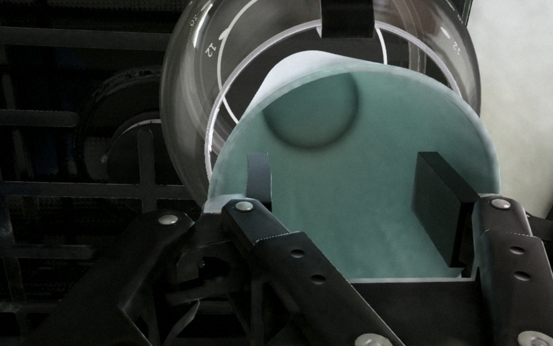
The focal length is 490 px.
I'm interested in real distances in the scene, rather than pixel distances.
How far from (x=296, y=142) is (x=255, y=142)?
4.6cm

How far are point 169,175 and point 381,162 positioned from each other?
0.195m

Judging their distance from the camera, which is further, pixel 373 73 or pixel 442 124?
pixel 373 73

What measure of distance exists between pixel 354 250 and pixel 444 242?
0.055 metres

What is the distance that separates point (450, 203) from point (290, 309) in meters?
0.073

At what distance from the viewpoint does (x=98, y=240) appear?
42.5 cm

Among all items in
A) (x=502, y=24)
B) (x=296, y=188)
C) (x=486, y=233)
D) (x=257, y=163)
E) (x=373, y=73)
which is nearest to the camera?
(x=486, y=233)

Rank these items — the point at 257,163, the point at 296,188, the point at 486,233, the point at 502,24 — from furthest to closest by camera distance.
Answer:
1. the point at 502,24
2. the point at 296,188
3. the point at 257,163
4. the point at 486,233

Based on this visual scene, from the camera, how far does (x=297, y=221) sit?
212 millimetres

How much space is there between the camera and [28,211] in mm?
406

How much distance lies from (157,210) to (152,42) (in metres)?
0.203

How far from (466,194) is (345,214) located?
0.084m

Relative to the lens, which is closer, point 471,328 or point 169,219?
point 471,328

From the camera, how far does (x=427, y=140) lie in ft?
0.615

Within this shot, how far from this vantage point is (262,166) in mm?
153

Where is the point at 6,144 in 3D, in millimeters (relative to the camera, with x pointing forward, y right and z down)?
(380, -208, -22)

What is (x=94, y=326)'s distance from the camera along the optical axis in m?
0.083

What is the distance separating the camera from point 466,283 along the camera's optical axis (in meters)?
0.102

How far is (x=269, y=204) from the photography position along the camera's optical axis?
0.131 metres

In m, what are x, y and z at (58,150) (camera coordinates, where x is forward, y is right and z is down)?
(0.390, -0.173, -0.018)

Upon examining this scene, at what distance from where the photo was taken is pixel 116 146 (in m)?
0.362

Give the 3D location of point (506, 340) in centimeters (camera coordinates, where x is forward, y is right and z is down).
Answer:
(7.6, 3.6, 2.6)

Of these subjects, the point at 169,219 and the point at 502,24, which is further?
the point at 502,24
